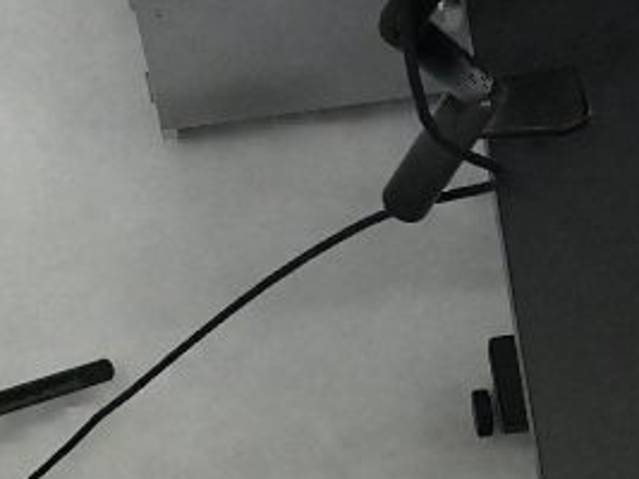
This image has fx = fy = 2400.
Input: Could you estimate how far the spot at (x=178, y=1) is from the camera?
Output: Roughly 1.65 m.
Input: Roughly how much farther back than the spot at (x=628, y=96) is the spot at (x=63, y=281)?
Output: The spot at (x=63, y=281) is 0.76 m farther back.
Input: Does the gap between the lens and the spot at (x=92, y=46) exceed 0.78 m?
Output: yes
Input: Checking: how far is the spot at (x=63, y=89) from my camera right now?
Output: 1.91 m.
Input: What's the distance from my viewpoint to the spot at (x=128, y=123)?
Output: Depth: 1.90 m.
